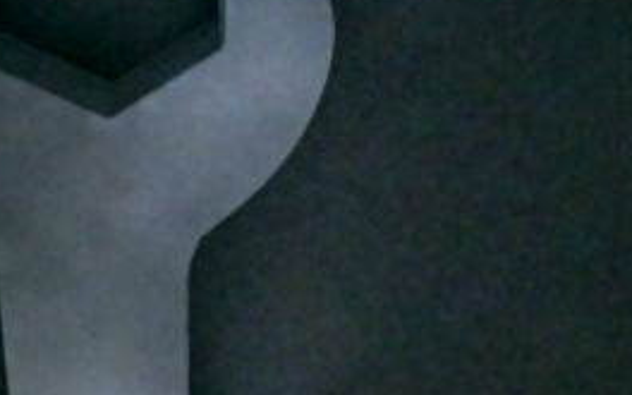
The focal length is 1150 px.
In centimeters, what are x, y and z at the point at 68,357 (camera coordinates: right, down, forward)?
(-2.7, 1.8, 12.5)

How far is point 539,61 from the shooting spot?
0.128m

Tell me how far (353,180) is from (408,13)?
0.77 inches

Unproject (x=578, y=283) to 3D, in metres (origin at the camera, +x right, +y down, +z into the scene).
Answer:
(0.031, 0.010, 0.142)

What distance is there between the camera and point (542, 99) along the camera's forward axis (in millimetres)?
130

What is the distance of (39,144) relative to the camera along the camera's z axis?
0.370ft

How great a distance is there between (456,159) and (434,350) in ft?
0.085

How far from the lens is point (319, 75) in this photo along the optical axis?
113mm

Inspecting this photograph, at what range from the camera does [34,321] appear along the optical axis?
0.122 metres

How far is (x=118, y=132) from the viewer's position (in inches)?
4.46

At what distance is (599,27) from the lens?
0.127 meters

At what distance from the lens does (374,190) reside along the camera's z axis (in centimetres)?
13.2
